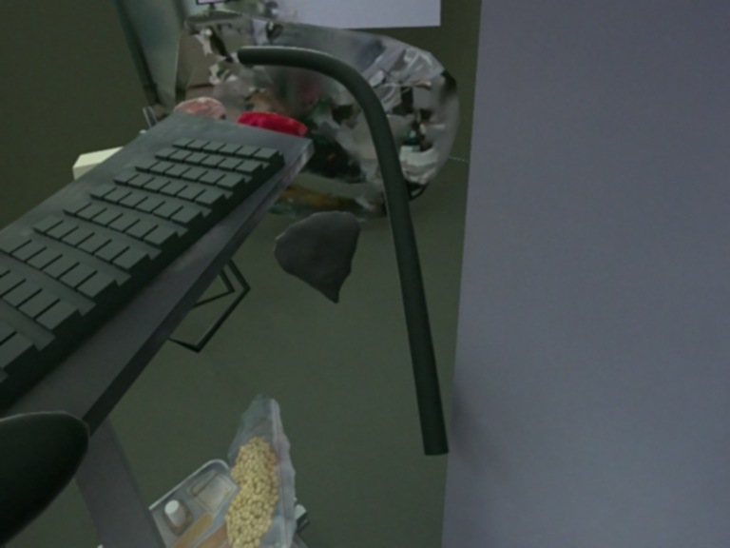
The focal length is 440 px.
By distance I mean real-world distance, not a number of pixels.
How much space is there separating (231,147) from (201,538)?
391mm

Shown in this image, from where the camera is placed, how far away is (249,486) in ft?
1.537

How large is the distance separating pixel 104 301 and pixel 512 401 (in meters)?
0.219

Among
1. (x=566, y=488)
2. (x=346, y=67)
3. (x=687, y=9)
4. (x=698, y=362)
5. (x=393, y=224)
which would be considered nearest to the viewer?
(x=687, y=9)

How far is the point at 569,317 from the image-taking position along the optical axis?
0.397ft

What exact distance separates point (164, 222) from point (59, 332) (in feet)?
0.338

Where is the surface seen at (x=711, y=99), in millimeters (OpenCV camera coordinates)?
(62, -31, 79)

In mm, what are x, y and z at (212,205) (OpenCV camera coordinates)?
(-108, -49, 313)

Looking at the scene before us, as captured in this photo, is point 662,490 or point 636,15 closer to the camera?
point 636,15

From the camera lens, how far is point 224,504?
47.2 cm

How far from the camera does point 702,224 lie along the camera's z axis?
8.8 centimetres

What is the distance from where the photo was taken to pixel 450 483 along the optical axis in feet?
0.698

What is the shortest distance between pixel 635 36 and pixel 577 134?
0.069 feet

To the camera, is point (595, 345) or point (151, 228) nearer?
point (595, 345)

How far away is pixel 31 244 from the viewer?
11.26 inches

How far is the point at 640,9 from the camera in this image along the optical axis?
3.19 inches

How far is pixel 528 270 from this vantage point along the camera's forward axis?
12.5 centimetres
